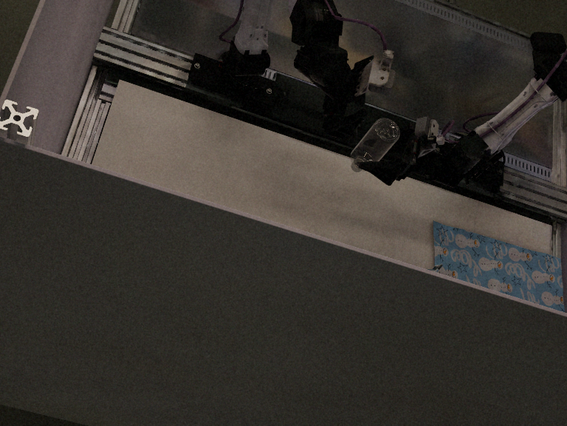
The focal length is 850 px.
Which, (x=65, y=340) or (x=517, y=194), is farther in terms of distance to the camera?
(x=517, y=194)

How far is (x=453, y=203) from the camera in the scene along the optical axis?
206.3 centimetres

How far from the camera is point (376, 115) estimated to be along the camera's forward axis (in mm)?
2100

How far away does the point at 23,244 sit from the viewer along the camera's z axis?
95.0cm

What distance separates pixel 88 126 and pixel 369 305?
1.092 metres

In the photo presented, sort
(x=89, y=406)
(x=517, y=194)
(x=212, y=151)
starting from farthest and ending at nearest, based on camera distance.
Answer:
(x=517, y=194), (x=212, y=151), (x=89, y=406)

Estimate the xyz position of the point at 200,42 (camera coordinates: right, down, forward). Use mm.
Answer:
(-195, -400, 2017)

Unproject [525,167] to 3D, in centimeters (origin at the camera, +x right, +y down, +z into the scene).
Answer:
(62.3, -11.7, 218.8)

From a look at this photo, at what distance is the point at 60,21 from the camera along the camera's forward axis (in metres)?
1.025

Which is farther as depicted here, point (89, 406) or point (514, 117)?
point (514, 117)

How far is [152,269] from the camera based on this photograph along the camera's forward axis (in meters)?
0.952

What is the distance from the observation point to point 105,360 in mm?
1268

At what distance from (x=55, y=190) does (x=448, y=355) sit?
50.2cm

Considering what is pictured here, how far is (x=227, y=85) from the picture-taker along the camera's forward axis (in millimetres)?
1950

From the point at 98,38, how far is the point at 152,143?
269 millimetres

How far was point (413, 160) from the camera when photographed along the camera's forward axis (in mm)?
1707

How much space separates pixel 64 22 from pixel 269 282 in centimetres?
43.4
